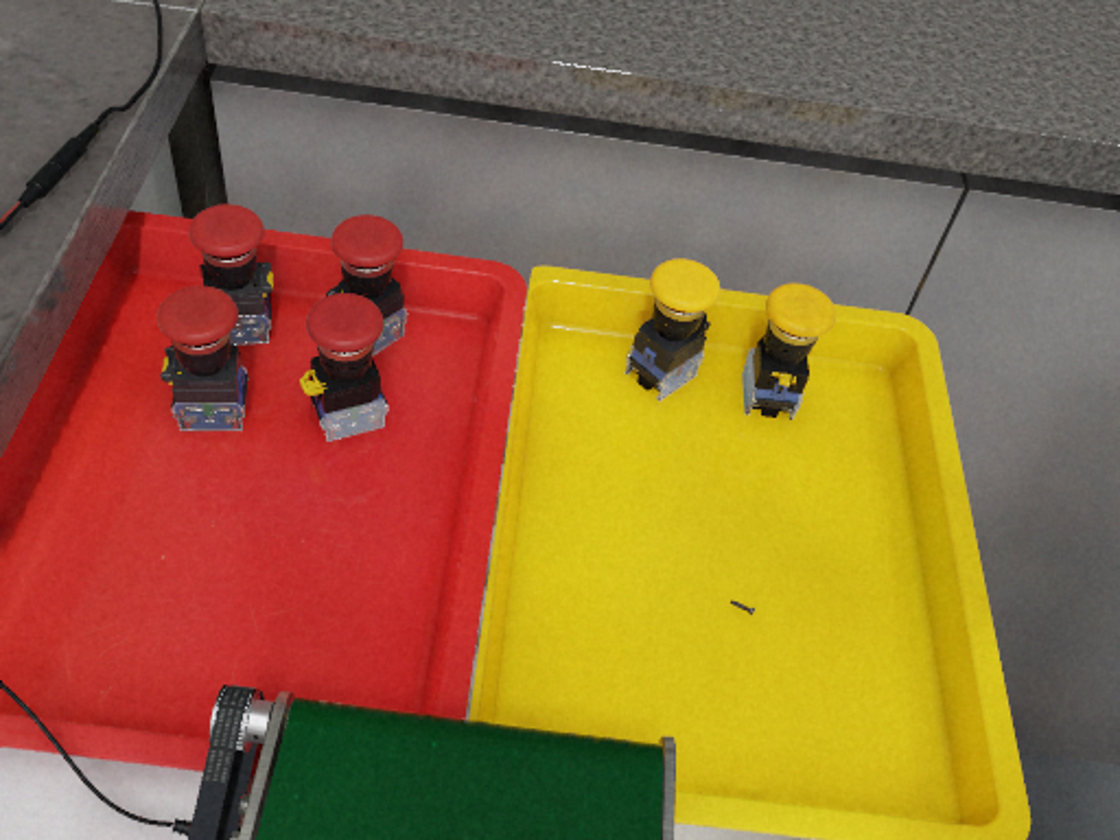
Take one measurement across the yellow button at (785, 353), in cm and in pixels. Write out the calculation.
Physical size ≈ 7.9 cm
Endpoints: (764, 415), (809, 286)
Size in pixels = sqrt((809 - 764)^2 + (415 - 286)^2) = 137 px
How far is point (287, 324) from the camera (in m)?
0.651
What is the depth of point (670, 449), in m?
0.624
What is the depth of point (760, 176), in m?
0.760
